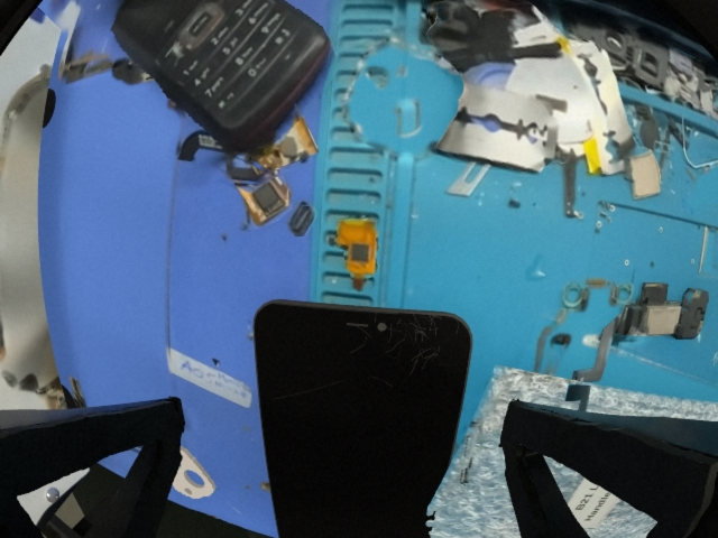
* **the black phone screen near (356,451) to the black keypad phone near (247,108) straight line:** 12.1 cm
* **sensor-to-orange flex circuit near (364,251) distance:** 10.4 cm
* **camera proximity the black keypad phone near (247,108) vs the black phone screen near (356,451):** The black keypad phone
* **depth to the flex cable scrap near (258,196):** 10.9 cm
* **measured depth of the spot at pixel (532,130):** 8.8 cm
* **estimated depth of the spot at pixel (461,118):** 9.1 cm
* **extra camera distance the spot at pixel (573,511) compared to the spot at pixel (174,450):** 3.0 cm
